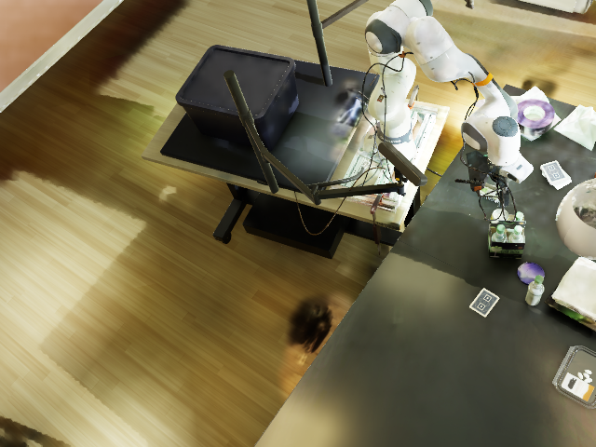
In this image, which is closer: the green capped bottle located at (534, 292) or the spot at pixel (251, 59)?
green capped bottle located at (534, 292)
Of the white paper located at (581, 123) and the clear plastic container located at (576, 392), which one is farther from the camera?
white paper
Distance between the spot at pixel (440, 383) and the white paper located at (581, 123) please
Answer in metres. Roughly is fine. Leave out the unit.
1.2
